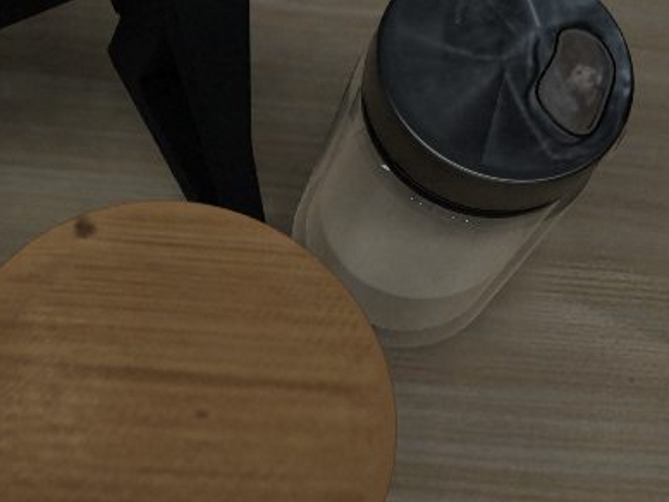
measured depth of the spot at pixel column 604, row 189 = 42.0cm
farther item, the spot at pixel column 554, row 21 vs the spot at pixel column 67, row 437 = The spot at pixel column 554, row 21
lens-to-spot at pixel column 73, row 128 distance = 39.7cm
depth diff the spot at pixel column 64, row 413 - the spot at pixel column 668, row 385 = -19.2cm
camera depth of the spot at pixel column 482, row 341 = 39.6cm
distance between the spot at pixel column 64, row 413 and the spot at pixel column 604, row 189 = 24.4cm
